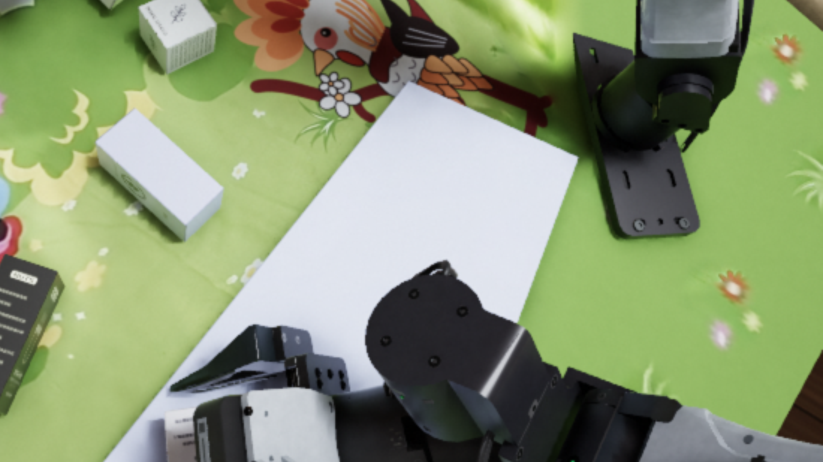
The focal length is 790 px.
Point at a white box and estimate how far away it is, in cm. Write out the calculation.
Position in the image: (175, 183)
Opposite edges: (110, 128), (208, 219)
Size in the image = √((208 - 110)² + (219 - 128)²) = 134 px
Actual size ≈ 8.9 cm
Distance from the camera = focal length · actual size / size in the image = 790 · 8.9 / 134 = 52.5 cm
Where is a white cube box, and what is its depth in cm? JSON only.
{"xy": [172, 36], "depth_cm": 55.1}
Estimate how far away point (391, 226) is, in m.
0.56
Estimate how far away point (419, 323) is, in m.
0.36
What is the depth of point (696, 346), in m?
0.59
